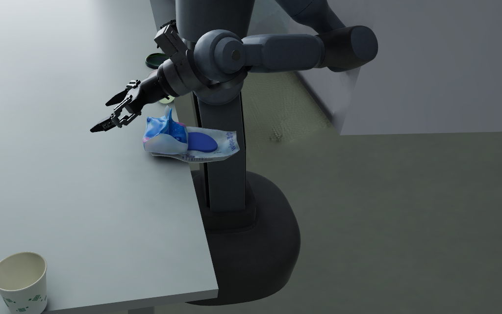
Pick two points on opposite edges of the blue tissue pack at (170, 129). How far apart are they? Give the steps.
True size ≈ 10.4 cm
Endpoints: (145, 129), (187, 129)
Size in pixels = 187 - 145 = 42 px
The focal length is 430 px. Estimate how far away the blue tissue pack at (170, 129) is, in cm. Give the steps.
Distance from the camera = focal length · true size / size in pixels = 430 · 10.4 / 42 = 106.5 cm
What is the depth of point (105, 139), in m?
1.059
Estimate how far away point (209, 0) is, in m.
1.033
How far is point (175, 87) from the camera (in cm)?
80.1
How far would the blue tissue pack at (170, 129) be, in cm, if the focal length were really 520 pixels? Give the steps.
Distance from the camera = focal length · true size / size in pixels = 520 · 10.4 / 42 = 128.8 cm
